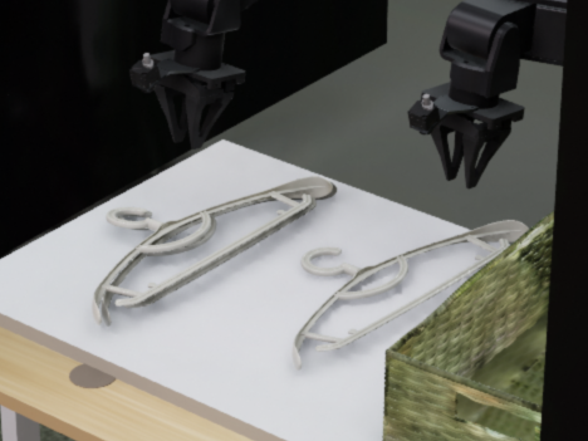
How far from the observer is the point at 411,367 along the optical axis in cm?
260.8

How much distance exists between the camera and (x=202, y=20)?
9.579 feet

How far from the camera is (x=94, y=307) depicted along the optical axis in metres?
2.861

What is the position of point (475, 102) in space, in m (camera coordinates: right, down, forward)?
(0.200, -0.130, 2.785)

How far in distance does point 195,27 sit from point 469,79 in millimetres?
352

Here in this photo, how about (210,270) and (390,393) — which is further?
(210,270)

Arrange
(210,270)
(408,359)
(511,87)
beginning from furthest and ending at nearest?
(210,270)
(511,87)
(408,359)

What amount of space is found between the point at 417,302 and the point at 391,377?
299 millimetres

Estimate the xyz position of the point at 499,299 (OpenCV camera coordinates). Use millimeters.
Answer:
(229, 88, 2814)

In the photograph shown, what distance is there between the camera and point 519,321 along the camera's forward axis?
112.95 inches

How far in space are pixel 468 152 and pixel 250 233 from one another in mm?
344

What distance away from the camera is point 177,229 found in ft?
10.100

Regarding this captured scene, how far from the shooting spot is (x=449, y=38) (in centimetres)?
278.1

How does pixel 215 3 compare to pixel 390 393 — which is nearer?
pixel 390 393

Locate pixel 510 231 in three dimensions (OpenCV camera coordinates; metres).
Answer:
(0.264, 0.014, 3.071)

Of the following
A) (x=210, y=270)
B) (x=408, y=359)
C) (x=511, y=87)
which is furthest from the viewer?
(x=210, y=270)

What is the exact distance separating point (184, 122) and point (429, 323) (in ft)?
1.583

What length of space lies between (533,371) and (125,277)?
1.652 feet

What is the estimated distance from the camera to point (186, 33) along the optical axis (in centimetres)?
291.9

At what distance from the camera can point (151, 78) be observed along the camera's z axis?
2.887 meters

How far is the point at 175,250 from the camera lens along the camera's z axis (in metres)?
3.026

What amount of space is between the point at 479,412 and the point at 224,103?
19.97 inches

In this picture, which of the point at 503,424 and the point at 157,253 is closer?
the point at 503,424
